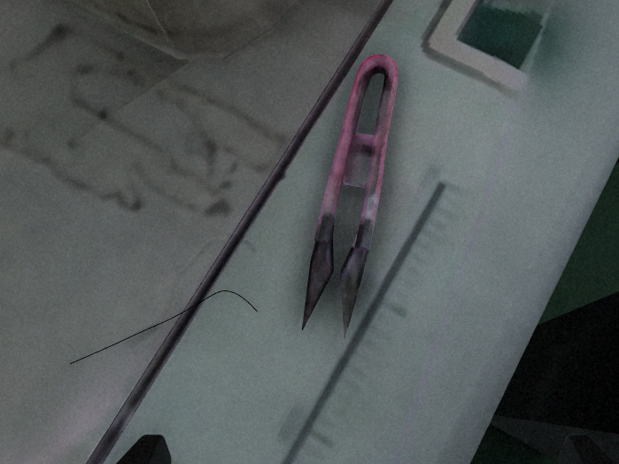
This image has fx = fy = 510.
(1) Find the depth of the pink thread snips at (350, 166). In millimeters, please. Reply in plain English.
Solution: The pink thread snips at (350, 166) sits about 191 mm away.
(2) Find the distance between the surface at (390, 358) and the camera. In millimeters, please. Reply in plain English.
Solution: Depth: 174 mm.
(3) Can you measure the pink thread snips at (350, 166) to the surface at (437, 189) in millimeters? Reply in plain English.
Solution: Estimated: 34 mm.
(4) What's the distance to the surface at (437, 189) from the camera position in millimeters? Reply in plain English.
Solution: About 191 mm.
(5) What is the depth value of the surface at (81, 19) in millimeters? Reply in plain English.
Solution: Looks like 230 mm.
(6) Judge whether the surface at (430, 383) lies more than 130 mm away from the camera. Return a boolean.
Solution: true
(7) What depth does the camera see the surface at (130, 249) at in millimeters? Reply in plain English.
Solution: I'd say 196 mm.
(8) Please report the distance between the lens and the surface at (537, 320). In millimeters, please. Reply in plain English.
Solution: I'd estimate 178 mm.
